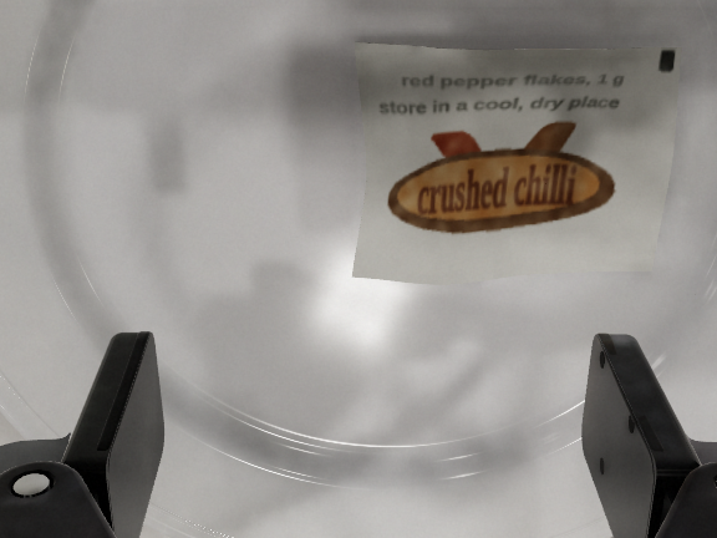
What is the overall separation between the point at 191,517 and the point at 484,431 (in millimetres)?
67

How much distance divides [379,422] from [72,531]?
120mm

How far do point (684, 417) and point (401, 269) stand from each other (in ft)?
0.224

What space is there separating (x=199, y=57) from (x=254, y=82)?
0.011m

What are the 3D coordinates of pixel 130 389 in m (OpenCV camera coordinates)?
(-0.032, 0.017, 0.147)

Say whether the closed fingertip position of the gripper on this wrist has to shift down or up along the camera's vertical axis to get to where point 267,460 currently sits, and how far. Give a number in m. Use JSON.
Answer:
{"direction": "down", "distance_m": 0.026}

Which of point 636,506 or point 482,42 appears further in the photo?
point 482,42

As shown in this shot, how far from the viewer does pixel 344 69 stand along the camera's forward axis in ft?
0.643

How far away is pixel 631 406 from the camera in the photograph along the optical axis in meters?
0.143

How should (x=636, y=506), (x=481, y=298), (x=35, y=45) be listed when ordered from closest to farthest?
1. (x=636, y=506)
2. (x=35, y=45)
3. (x=481, y=298)

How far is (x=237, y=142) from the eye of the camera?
20.2cm

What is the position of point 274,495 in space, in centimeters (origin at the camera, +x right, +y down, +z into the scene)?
(-1.8, 5.0, 23.0)

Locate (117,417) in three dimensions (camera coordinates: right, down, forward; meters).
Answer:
(-0.032, 0.020, 0.140)

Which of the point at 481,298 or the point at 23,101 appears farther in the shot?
the point at 481,298

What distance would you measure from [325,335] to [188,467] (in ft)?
0.137

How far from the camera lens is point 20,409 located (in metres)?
0.216

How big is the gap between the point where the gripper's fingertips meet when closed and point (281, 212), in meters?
0.045

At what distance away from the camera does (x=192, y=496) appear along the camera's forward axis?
0.747ft

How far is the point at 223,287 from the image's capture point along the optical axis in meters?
0.215

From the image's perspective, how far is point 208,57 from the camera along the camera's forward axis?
19.5cm

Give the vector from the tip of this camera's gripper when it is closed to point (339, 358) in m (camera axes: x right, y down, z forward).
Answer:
(-0.006, 0.003, 0.046)

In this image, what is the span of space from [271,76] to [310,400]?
0.235 ft

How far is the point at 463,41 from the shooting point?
0.636 ft

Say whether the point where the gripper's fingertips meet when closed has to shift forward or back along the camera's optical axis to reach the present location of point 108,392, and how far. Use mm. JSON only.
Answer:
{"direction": "back", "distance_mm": 30}

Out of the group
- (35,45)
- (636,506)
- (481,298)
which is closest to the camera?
(636,506)

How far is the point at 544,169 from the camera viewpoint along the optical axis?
0.202 m

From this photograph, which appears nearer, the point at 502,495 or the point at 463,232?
the point at 463,232
